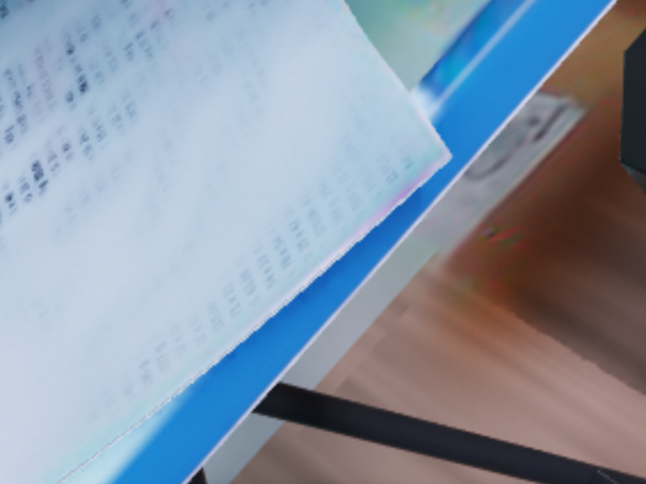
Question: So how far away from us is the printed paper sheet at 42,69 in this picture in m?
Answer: 0.493 meters

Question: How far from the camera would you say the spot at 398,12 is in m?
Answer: 0.429 meters

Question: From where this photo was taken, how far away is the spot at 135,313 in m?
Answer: 0.412 meters

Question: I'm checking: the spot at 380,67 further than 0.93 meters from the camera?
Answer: No

